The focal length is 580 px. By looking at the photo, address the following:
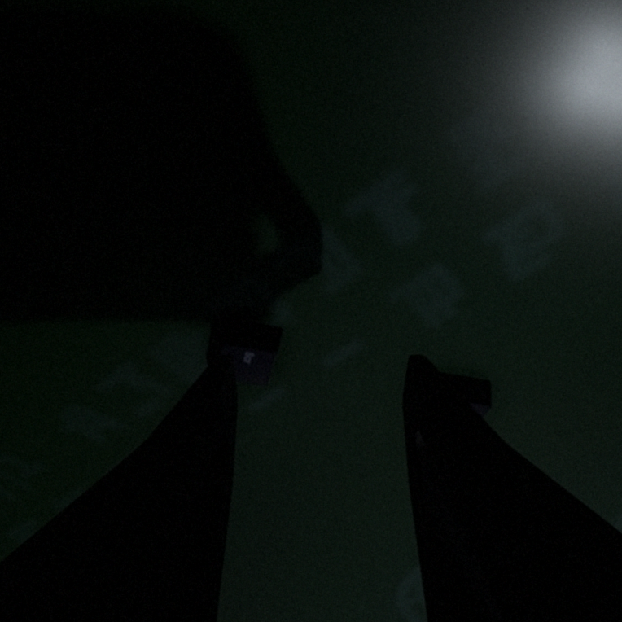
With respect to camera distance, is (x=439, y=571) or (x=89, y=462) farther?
(x=89, y=462)

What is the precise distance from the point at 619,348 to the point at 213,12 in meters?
0.135

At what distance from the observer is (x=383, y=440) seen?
7.23 inches

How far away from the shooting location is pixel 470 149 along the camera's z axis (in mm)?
127

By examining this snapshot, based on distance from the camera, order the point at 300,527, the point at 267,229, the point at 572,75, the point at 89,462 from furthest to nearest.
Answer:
1. the point at 300,527
2. the point at 89,462
3. the point at 267,229
4. the point at 572,75

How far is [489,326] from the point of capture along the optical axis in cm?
15.7

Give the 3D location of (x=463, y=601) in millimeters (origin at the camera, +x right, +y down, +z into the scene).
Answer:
(25, 47, 94)

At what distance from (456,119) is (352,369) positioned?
2.92 inches

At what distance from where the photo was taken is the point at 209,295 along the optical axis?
0.151m

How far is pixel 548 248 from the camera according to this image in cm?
14.2

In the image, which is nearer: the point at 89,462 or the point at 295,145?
the point at 295,145

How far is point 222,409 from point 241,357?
55 mm

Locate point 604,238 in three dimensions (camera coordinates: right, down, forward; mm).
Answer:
(72, -18, 141)

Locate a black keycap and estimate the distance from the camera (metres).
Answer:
(262, 340), 0.153 metres

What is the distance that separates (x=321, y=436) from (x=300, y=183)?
0.281 feet

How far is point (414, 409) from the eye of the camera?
10.6 centimetres

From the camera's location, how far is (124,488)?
70 mm

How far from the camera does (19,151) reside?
12.8cm
